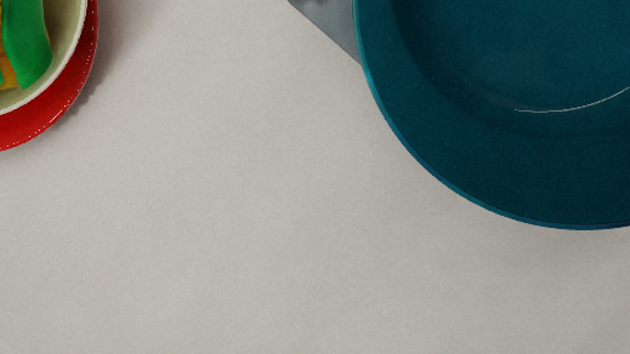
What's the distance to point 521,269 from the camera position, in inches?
It's about 14 in away.
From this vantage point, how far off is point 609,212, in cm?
The depth is 26 cm.
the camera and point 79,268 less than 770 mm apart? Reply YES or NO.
YES
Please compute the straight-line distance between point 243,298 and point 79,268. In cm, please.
Roughly 6 cm in a straight line.
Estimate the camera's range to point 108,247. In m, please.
Its depth is about 0.36 m.
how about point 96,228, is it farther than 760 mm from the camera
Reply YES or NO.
NO
